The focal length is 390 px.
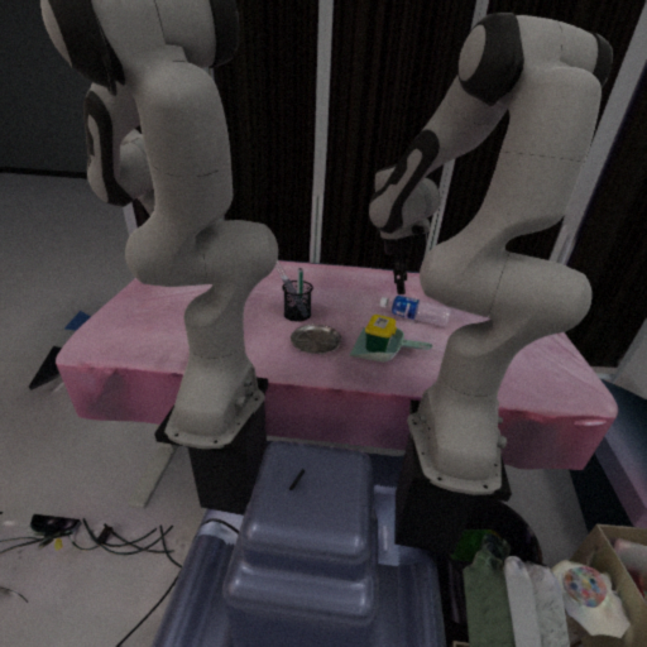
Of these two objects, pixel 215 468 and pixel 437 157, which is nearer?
pixel 437 157

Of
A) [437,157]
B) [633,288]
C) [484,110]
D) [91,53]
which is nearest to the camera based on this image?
[91,53]

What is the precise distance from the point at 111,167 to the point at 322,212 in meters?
1.051

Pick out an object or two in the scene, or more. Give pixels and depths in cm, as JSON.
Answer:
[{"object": "metal plate", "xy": [301, 339], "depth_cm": 108.8}, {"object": "black mesh holder", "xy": [298, 317], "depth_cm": 115.8}, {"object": "clear plastic bottle", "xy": [406, 311], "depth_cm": 117.1}, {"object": "green dustpan", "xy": [394, 340], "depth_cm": 110.1}]

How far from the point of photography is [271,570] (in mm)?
625

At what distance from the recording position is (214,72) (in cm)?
159.9

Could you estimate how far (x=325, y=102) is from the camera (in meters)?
1.448

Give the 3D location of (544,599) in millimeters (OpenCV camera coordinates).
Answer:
(510, 639, 907)

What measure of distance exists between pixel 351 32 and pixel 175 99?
3.936 ft

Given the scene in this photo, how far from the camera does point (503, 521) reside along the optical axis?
1.191 m

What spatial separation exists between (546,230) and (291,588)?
4.829 ft

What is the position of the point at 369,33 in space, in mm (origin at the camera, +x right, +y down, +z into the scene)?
(159, -998, 1349)

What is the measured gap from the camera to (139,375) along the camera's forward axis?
0.966 m

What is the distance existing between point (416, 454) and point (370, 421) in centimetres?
23.1

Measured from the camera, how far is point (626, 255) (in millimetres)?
1518

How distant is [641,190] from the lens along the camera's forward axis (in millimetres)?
1387

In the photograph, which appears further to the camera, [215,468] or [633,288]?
[633,288]

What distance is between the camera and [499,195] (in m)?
0.559
